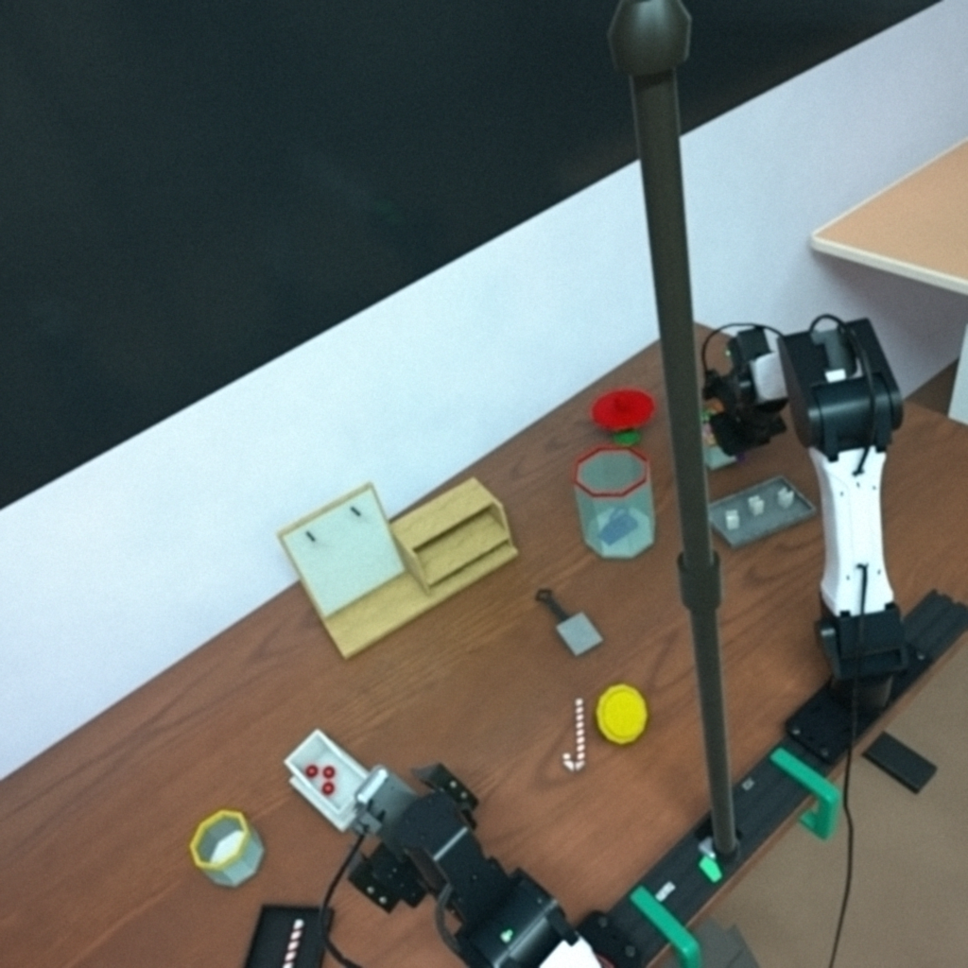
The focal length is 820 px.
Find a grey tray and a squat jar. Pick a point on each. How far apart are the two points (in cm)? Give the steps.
Grey tray: pixel (756, 510), depth ≈ 126.1 cm
Squat jar: pixel (232, 850), depth ≈ 103.2 cm
Gap across the image ≈ 85.2 cm
Depth gap = 126.1 - 103.2 = 22.9 cm
Straight-line distance = √(gap across the image² + depth gap²) = √(85.2² + 22.9²) = 88.2 cm
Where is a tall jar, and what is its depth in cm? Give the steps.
Position in the image: (628, 507)
Edges: (608, 446), (620, 557)
Apparent span = √((620 - 608)² + (557 - 446)²) = 112 px
Real span ≈ 17.3 cm
Distance from the camera = focal length × real span / apparent span = 820 × 17.3 / 112 = 126.7 cm
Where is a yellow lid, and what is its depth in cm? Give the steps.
Position in the image: (621, 711)
Edges: (616, 686), (626, 742)
Apparent span = √((626 - 616)² + (742 - 686)²) = 57 px
Real span ≈ 6.9 cm
Distance from the camera = focal length × real span / apparent span = 820 × 6.9 / 57 = 99.3 cm
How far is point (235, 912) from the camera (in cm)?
97.9
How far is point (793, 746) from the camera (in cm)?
96.7
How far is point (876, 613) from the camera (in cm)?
89.4
